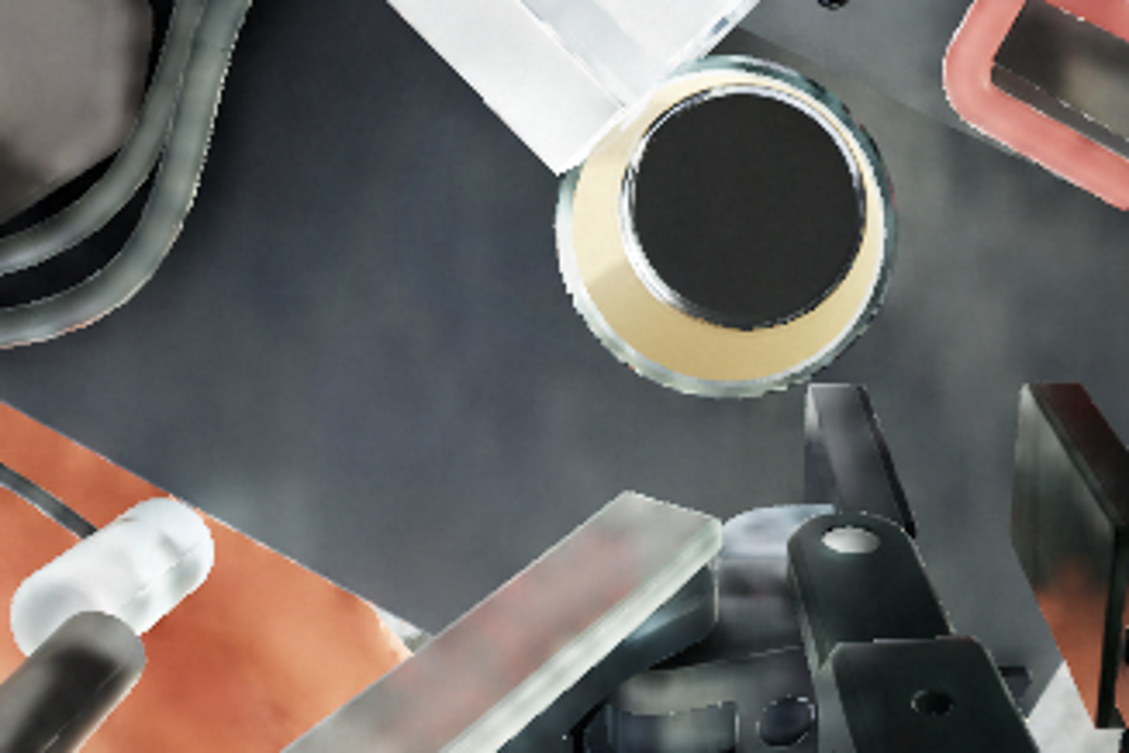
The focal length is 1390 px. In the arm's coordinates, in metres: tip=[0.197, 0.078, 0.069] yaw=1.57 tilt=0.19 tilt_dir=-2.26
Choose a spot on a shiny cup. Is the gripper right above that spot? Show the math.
Shiny cup: at (664, 233)
Going straight down, the gripper lands at: (921, 300)
Offset right in the picture ≈ -0.048 m
Offset up in the picture ≈ 0.012 m
Picture right, in the arm's axes = (cos(yaw), sin(yaw)) = (cos(1.57), sin(1.57)) = (0.001, 1.000)
Picture up, in the arm's axes = (-sin(yaw), cos(yaw)) = (-1.000, 0.001)
Move = offset right × picture right + offset up × picture up = -0.048 × (0.001, 1.000) + 0.012 × (-1.000, 0.001) = (-0.012, -0.048) m
Goal = tip + move = (0.197, 0.078) + (-0.012, -0.048) = (0.185, 0.030) m
Length of the move = √((-0.012)² + (-0.048)²) = 0.049 m
Lined up (within 0.02 m)? 0.049 ≥ 0.02, so no
